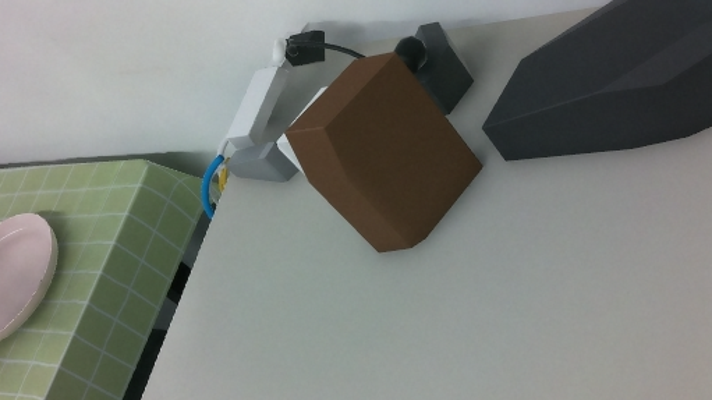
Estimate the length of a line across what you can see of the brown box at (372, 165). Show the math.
Real span ~ 10.8 cm
Endpoints: (333, 206), (435, 103)
Apparent span = sqrt((435 - 333)**2 + (206 - 103)**2) = 145 px
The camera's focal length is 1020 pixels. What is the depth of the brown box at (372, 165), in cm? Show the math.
Distance from the camera = focal length * real span / apparent span = 1020 * 10.8 / 145 = 76.0 cm
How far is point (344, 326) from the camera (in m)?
0.81
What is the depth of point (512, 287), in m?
0.74
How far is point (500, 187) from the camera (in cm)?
79.0
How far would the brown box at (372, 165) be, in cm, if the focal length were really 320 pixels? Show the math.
Distance from the camera = focal length * real span / apparent span = 320 * 10.8 / 145 = 23.8 cm
